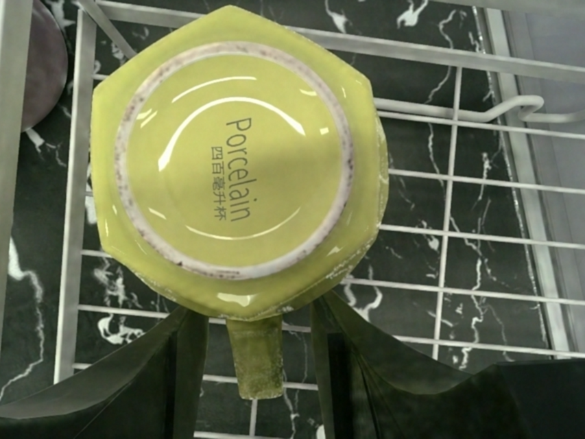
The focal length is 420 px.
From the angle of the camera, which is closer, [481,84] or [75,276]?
[75,276]

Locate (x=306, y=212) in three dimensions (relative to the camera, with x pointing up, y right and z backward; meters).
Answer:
(0.001, 0.003, -0.084)

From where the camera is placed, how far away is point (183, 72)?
0.081m

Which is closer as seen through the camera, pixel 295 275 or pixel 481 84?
pixel 295 275

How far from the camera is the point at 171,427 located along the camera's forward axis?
0.101 m

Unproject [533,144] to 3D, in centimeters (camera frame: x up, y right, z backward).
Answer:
(5.1, 16.3, -28.4)

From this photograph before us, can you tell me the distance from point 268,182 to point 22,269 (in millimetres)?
212

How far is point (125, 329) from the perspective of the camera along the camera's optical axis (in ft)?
0.781

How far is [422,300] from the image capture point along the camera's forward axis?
0.245m

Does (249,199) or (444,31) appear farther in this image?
(444,31)

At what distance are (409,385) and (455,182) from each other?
199 millimetres

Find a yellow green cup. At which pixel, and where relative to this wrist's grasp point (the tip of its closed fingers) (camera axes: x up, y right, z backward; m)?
(229, 112), offset (0.043, -0.003, 0.057)

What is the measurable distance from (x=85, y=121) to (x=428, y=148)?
0.179m

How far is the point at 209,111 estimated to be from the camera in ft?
0.275

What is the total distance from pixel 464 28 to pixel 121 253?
239 mm

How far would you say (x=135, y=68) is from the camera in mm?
82

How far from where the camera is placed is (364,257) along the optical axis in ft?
0.797

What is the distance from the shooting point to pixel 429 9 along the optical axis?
24.2 centimetres
